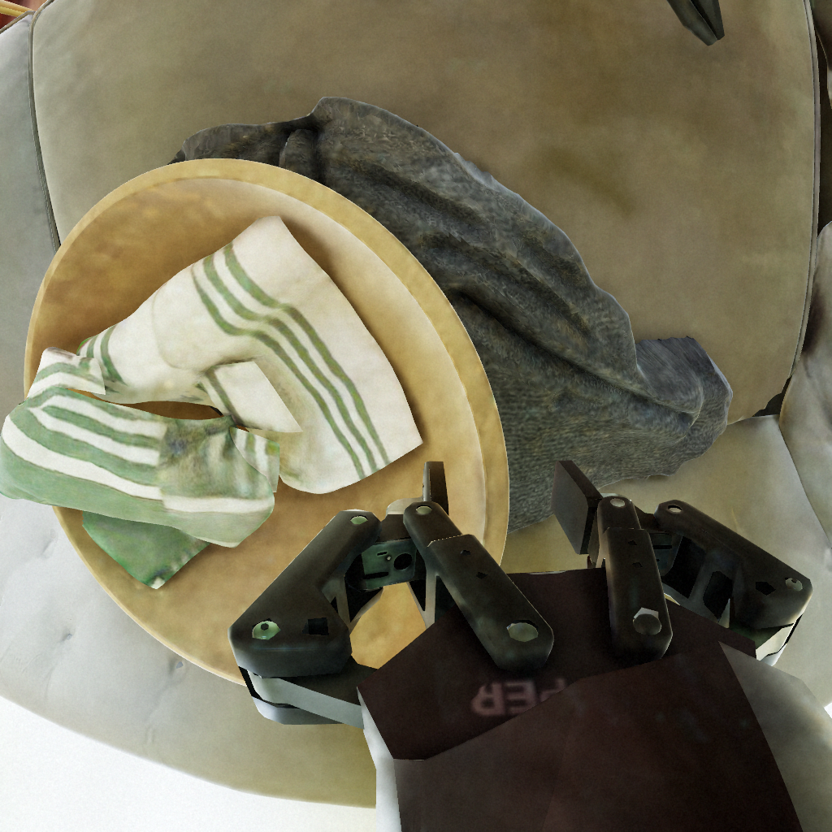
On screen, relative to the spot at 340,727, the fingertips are higher.
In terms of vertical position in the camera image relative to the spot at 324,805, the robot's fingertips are further up.
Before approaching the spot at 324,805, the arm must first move 13.0cm left and 41.2cm down.
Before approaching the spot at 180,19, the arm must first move 22.6cm left and 32.4cm up.
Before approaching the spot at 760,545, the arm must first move 31.0cm right and 14.3cm down.
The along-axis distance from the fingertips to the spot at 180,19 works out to 13.1cm.
